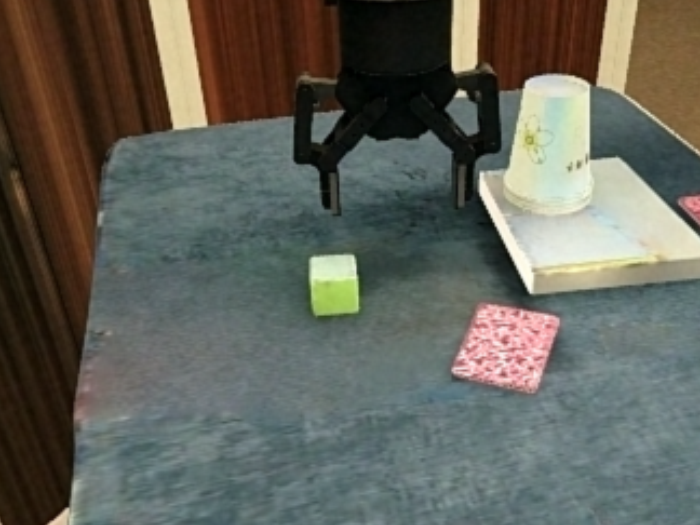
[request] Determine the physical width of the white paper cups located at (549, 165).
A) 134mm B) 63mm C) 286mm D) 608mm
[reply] B
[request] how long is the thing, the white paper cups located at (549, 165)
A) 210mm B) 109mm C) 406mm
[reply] B
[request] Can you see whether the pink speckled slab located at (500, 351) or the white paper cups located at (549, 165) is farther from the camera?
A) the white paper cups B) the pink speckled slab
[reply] A
